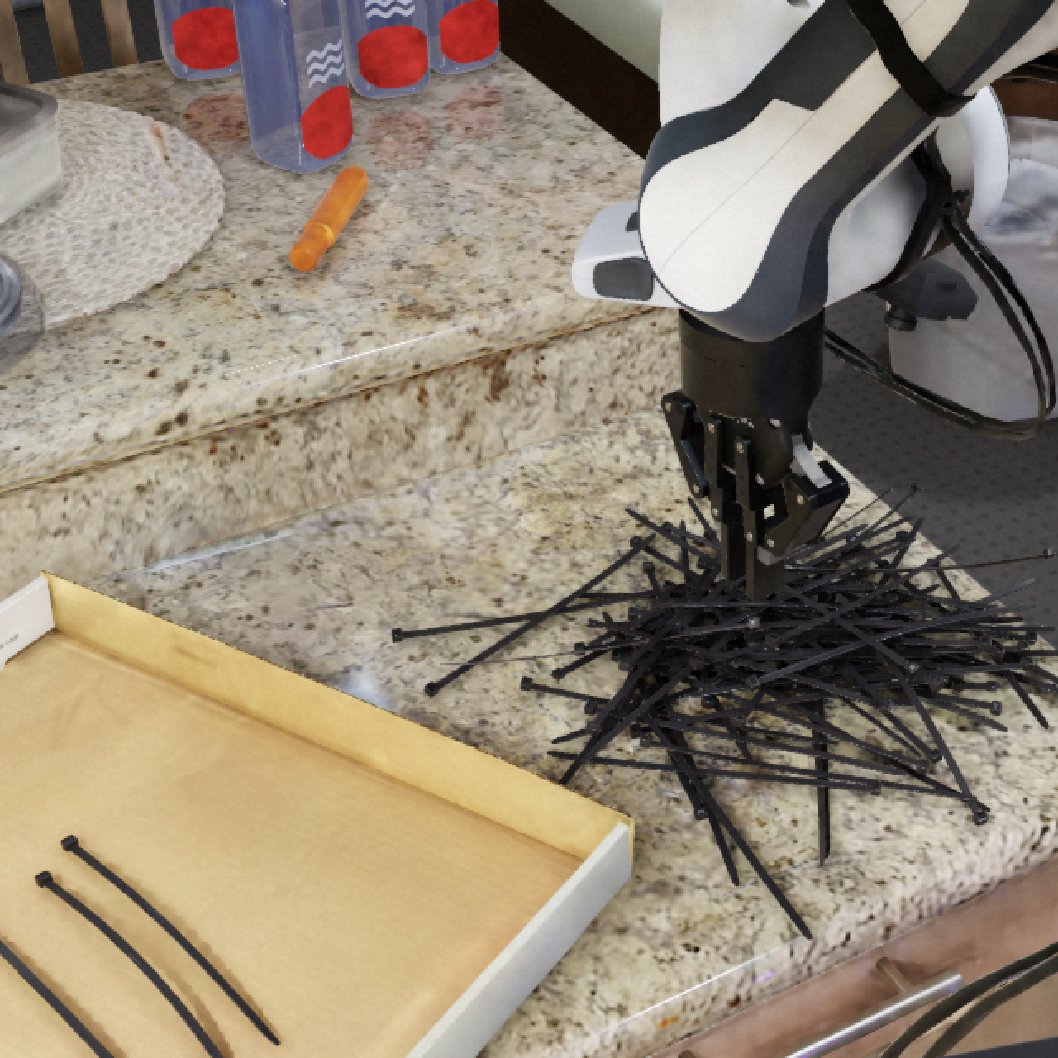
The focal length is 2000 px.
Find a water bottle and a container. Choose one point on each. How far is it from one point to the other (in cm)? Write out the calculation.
Water bottle: pixel (309, 61), depth ≈ 138.7 cm
Container: pixel (33, 159), depth ≈ 134.2 cm
Offset across the image ≈ 19.0 cm
Depth offset = 138.7 − 134.2 = 4.5 cm
Distance = √(offset across the image² + depth offset²) = √(19.0² + 4.5²) = 19.5 cm
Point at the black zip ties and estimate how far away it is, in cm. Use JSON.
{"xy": [714, 643], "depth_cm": 119.1}
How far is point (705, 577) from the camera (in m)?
1.244
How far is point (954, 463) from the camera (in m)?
2.918
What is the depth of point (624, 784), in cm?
110.6
